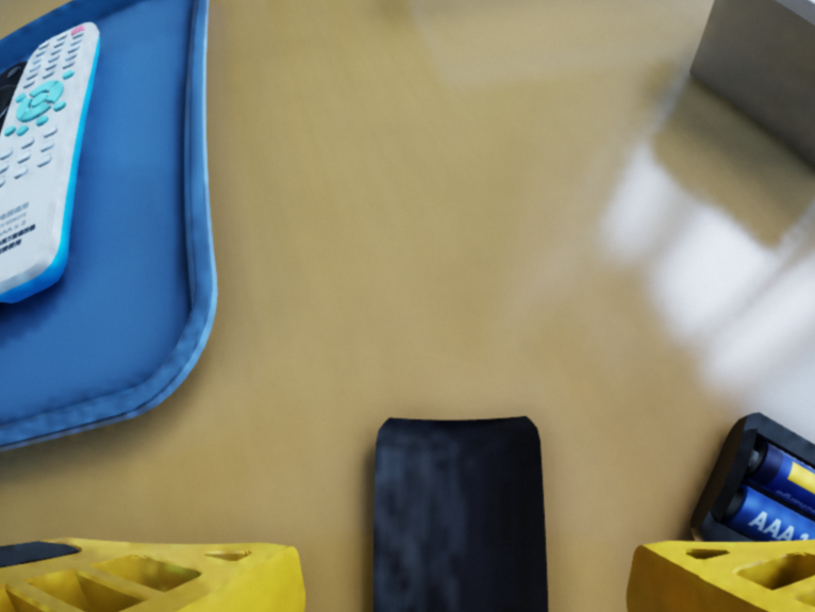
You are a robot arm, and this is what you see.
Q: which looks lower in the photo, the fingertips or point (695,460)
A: In the photo, the fingertips appear lower than point (695,460).
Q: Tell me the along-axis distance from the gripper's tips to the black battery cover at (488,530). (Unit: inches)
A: It's 1.2 inches.
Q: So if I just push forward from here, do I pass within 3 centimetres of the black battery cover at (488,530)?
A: Yes.
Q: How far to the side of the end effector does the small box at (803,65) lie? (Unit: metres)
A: Something like 0.123 metres to the right.
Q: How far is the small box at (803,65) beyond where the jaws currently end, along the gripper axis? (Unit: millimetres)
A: It's 75 millimetres.
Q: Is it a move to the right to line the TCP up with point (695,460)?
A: Yes.
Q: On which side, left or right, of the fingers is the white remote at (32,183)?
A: Hmm, left.
